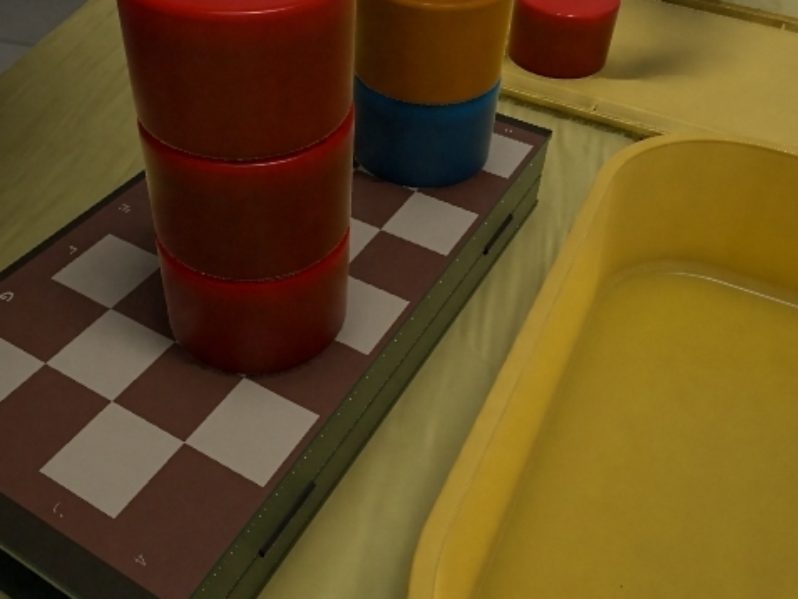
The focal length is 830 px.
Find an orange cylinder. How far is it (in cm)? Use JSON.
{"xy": [460, 59], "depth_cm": 26.9}
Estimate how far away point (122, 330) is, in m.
0.247
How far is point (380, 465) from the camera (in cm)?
25.9
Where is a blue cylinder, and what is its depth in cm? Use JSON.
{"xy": [397, 143], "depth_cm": 29.3}
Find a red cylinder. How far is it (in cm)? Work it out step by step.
Position in the image: (278, 335)
Edge pixels: (167, 305), (347, 298)
Span in the image = √((347 - 167)² + (305 - 298)²) = 180 px
Physical span ≈ 5.1 cm
Depth = focal length · physical span / span in the image = 830 · 5.1 / 180 = 23.5 cm
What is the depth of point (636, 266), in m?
0.325
